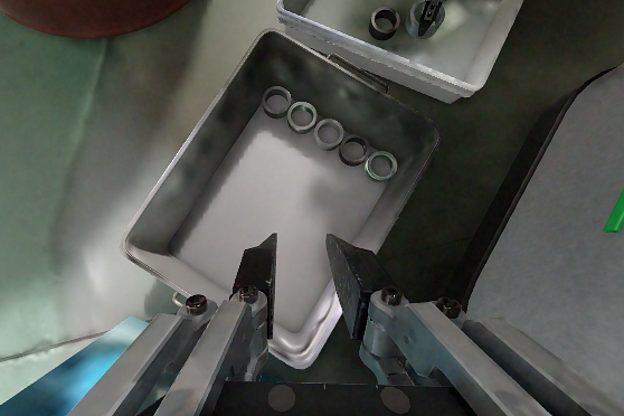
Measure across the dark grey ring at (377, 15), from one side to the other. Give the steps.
Actual span ≈ 5.1 cm
Edges: (371, 18), (396, 28)
Apparent span = sqrt((396 - 371)^2 + (28 - 18)^2) = 27 px
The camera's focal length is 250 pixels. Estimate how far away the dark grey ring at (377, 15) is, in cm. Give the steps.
Distance from the camera = focal length * actual span / apparent span = 250 * 5.1 / 27 = 47.2 cm
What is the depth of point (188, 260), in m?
0.436
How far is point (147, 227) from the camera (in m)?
0.361
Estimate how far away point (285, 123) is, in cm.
45.6
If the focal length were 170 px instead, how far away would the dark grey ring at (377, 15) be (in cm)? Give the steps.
Distance from the camera = focal length * actual span / apparent span = 170 * 5.1 / 27 = 32.1 cm
